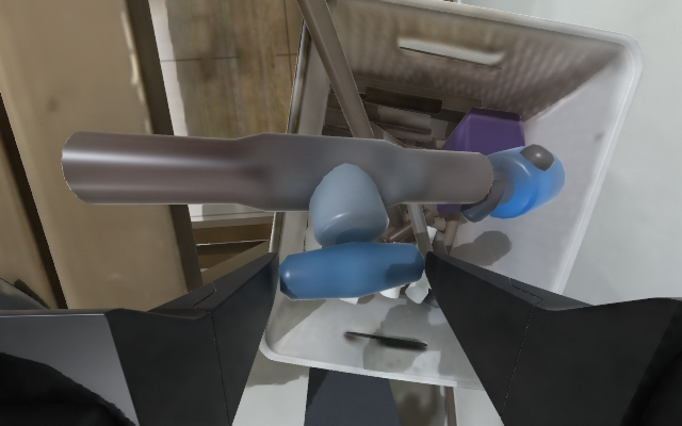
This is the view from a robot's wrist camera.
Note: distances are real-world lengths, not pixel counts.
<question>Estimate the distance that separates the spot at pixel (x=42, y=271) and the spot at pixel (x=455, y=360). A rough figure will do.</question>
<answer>40cm</answer>
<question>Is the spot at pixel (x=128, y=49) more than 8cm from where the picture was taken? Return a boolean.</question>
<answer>true</answer>
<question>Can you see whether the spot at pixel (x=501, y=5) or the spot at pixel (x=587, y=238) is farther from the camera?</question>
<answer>the spot at pixel (x=501, y=5)</answer>
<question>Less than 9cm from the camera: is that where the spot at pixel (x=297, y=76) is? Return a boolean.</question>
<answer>false</answer>
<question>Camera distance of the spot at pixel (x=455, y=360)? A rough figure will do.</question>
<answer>29cm</answer>
